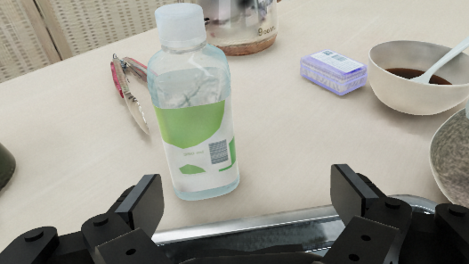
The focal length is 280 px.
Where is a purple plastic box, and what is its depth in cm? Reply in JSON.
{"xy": [330, 70], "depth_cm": 36.5}
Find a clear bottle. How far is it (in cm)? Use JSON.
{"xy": [211, 169], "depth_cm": 22.4}
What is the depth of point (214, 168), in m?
0.22
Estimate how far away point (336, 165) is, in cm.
13.7
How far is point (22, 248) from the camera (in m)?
0.09
